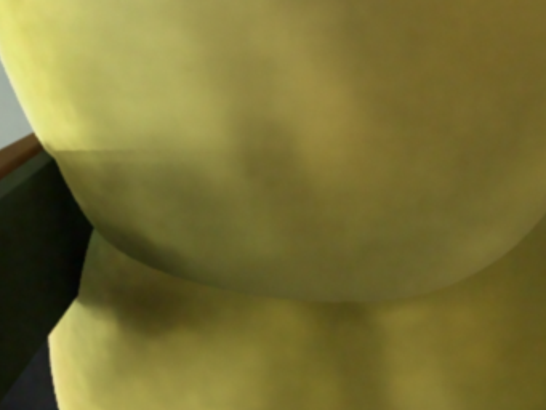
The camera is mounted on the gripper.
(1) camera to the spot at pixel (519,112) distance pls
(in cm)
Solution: About 6.2 cm
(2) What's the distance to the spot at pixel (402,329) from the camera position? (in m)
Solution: About 0.077 m
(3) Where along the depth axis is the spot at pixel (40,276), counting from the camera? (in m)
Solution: About 0.084 m
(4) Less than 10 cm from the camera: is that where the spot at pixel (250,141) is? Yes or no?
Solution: Yes
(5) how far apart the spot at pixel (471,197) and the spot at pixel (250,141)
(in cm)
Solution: About 2.2 cm
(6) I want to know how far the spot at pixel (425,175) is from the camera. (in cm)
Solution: About 6.4 cm
